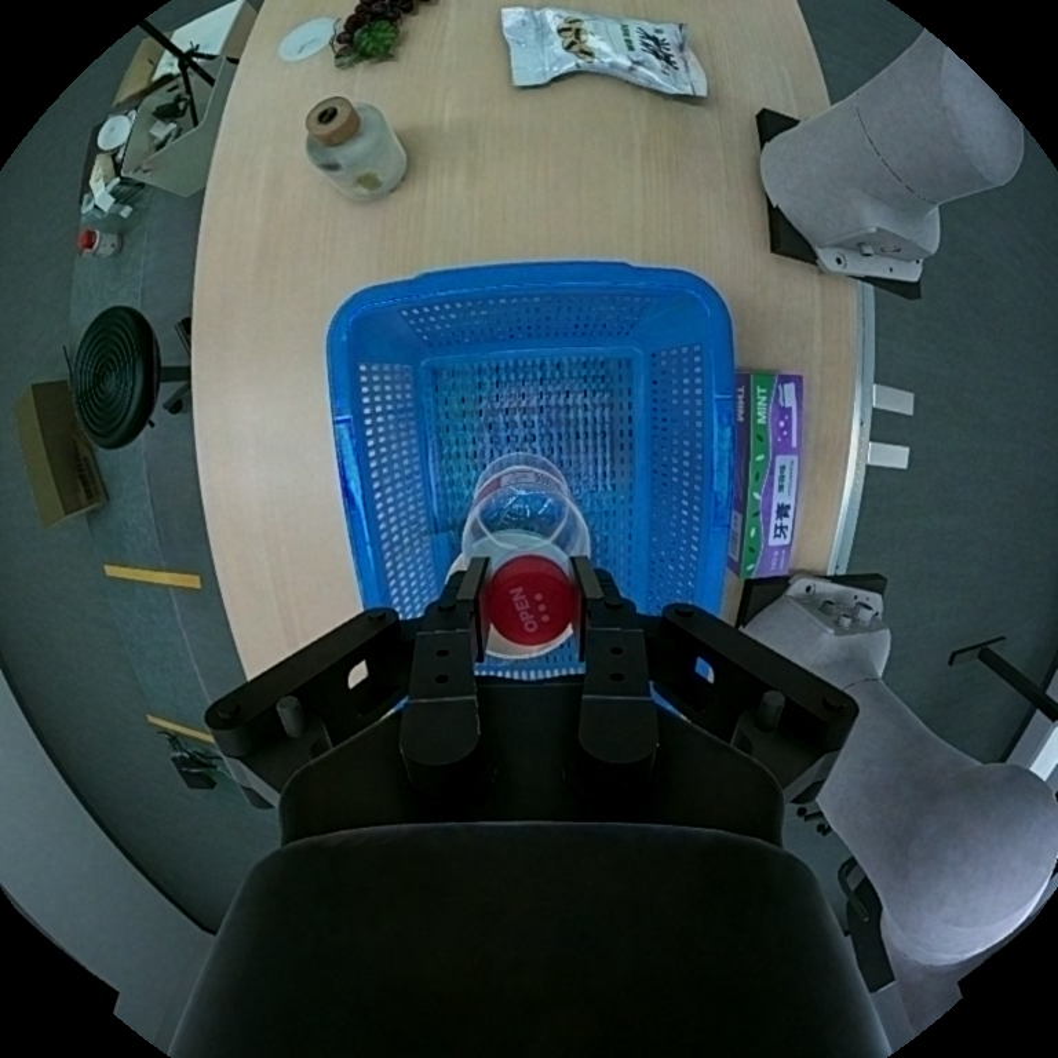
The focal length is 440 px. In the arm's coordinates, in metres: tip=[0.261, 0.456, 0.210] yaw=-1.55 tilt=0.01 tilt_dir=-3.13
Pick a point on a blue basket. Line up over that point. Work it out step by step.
Blue basket: at (391, 339)
Spot straight below the gripper: (530, 494)
Offset right in the image ≈ -0.103 m
Offset up in the image ≈ 0.114 m
Image right, in the arm's axes = (cos(yaw), sin(yaw)) = (cos(-1.55), sin(-1.55)) = (0.021, -1.000)
Image up, in the arm's axes = (-sin(yaw), cos(yaw)) = (1.000, 0.021)
Move = offset right · image right + offset up · image up = -0.103 · (0.021, -1.000) + 0.114 · (1.000, 0.021) = (0.112, 0.105) m
Goal = tip + move = (0.261, 0.456) + (0.112, 0.105) = (0.373, 0.561) m
Length of the move = √(0.112² + 0.105²) = 0.154 m
Already lined up (within 0.02 m)? 0.154 ≥ 0.02, so no
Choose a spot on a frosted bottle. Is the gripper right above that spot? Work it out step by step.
Frosted bottle: at (367, 161)
Spot straight below the gripper: (530, 494)
Offset right in the image ≈ -0.122 m
Offset up in the image ≈ 0.270 m
Image right, in the arm's axes = (cos(yaw), sin(yaw)) = (cos(-1.55), sin(-1.55)) = (0.021, -1.000)
Image up, in the arm's axes = (-sin(yaw), cos(yaw)) = (1.000, 0.021)
Move = offset right · image right + offset up · image up = -0.122 · (0.021, -1.000) + 0.270 · (1.000, 0.021) = (0.267, 0.128) m
Goal = tip + move = (0.261, 0.456) + (0.267, 0.128) = (0.528, 0.584) m
Length of the move = √(0.267² + 0.128²) = 0.296 m
Lined up (within 0.02 m)? 0.296 ≥ 0.02, so no
